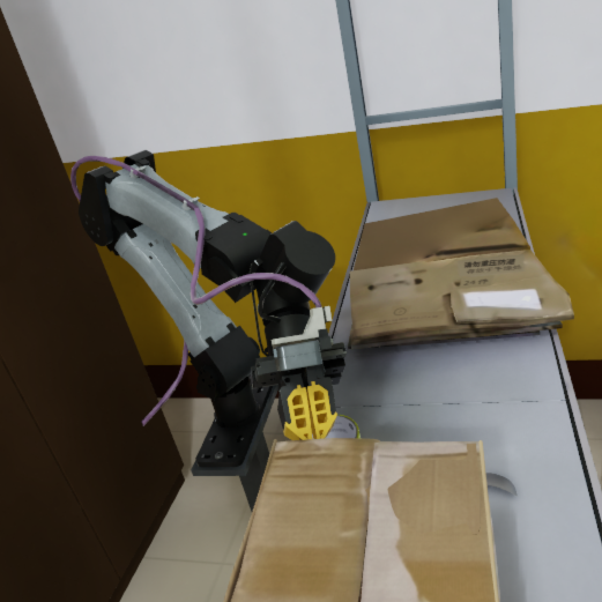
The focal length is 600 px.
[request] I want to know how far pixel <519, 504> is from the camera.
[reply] 72.2 centimeters
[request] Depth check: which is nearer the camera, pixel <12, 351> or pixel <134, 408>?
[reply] pixel <12, 351>
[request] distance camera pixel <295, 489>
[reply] 55.0 centimeters
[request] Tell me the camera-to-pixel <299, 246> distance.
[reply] 63.4 centimeters
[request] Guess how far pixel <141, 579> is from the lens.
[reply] 172.4 centimeters
